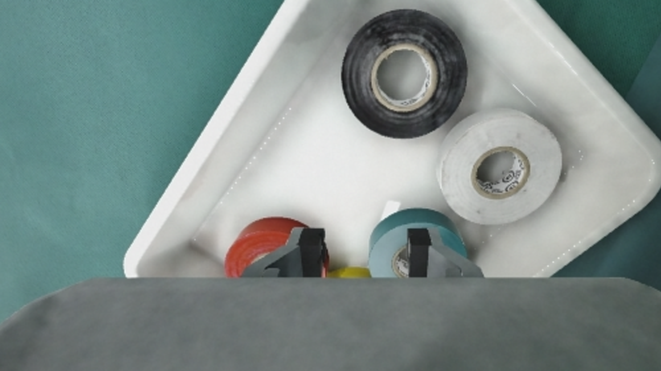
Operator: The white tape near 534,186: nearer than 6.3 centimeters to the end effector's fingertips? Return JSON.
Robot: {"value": false}
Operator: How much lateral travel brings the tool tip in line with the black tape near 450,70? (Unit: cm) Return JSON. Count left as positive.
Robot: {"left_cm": -4.6}
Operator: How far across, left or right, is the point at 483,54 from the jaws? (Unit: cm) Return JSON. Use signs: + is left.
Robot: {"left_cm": -6.9}
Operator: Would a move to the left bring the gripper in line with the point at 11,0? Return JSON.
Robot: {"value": true}
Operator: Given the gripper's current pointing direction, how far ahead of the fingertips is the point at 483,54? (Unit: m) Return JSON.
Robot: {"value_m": 0.074}
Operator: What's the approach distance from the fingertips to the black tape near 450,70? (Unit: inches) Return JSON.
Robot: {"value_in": 2.2}
